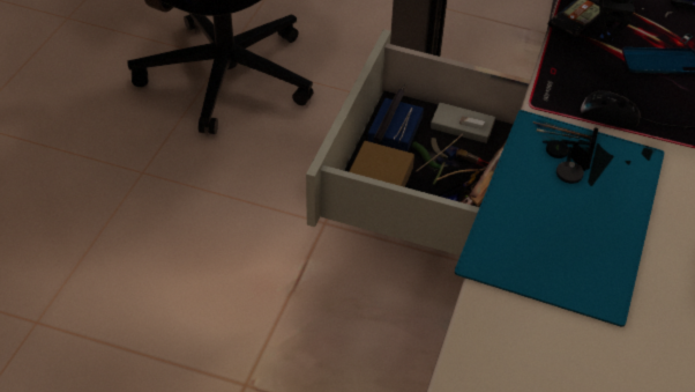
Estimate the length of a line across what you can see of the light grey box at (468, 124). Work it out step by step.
Real size ≈ 13.1 cm
Endpoints: (434, 115), (491, 130)
Apparent size = √((491 − 434)² + (130 − 115)²) = 59 px
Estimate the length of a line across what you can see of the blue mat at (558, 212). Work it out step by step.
Real size ≈ 29.9 cm
Endpoints: (487, 190), (645, 239)
Apparent size = √((645 − 487)² + (239 − 190)²) = 165 px
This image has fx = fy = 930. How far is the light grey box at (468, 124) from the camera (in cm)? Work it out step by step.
Depth = focal length × real size ÷ apparent size = 930 × 13.1 ÷ 59 = 206.5 cm
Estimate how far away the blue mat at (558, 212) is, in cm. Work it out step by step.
Depth = focal length × real size ÷ apparent size = 930 × 29.9 ÷ 165 = 168.5 cm
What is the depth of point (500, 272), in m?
1.60
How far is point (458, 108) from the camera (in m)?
2.08
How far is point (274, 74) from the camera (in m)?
2.89
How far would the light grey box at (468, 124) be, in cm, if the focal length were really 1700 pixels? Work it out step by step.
Depth = focal length × real size ÷ apparent size = 1700 × 13.1 ÷ 59 = 377.5 cm
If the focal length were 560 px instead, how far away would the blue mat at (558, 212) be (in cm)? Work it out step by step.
Depth = focal length × real size ÷ apparent size = 560 × 29.9 ÷ 165 = 101.5 cm
